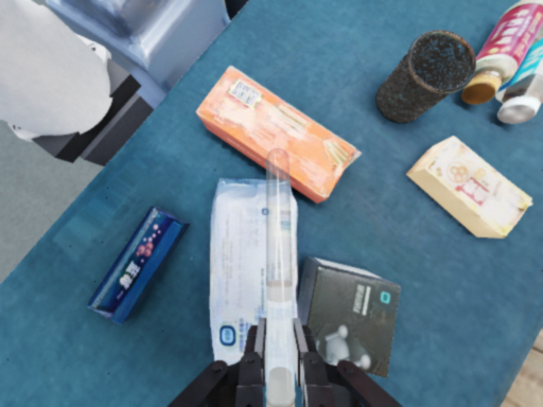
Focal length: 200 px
- From this vantage point, how far off is the yellow box located at 496,204?
[1] 17.0 centimeters
[2] 10.2 centimeters
[3] 28.1 centimeters
[4] 6.2 centimeters
- [3]
- Please give distance of the yellow box located at 496,204 from the spot at 370,372.
[1] 29.1 centimeters
[2] 11.0 centimeters
[3] 17.9 centimeters
- [1]
- How far away from the viewer does the orange box located at 307,145 sit?
[1] 44.1 centimeters
[2] 16.9 centimeters
[3] 27.3 centimeters
[4] 10.4 centimeters
- [3]
- how far apart the orange box located at 307,145 and the dark blue long box located at 162,237
[1] 252.7 centimeters
[2] 53.3 centimeters
[3] 116.1 centimeters
[4] 24.5 centimeters
- [4]
- If I'm looking through this camera, how far away is the black mesh pen holder located at 401,103?
[1] 29.2 centimeters
[2] 16.7 centimeters
- [1]
- distance camera the spot at 492,13
[1] 35.9 centimeters
[2] 75.5 centimeters
- [1]
